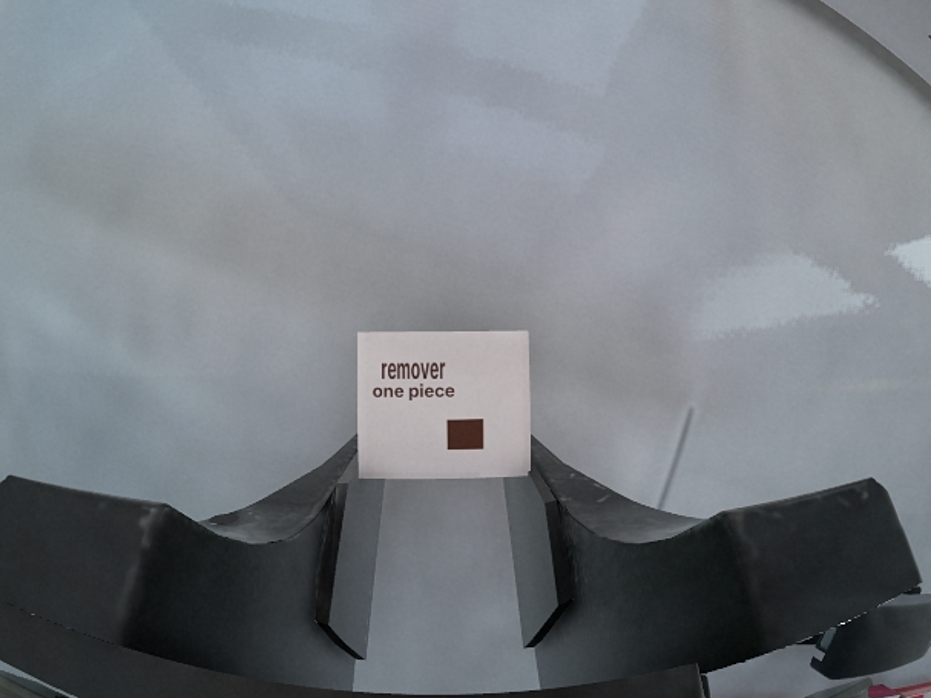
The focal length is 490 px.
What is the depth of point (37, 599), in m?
0.024
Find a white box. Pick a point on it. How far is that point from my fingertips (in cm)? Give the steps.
Where the fingertips would meet: pixel (441, 421), depth ≈ 13.9 cm
White box: pixel (459, 395), depth ≈ 10.2 cm
Ahead = object depth - fingertip depth = 10.2 - 13.9 = -3.7 cm
Right of the fingertips ≈ 0.4 cm
Down from the fingertips ≈ -1.5 cm
Straight-line distance = √(ahead² + right² + down²) = √((-3.7)² + 0.4² + (-1.5)²) = 4.0 cm
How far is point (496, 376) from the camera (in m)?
0.103
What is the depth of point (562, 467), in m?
0.099
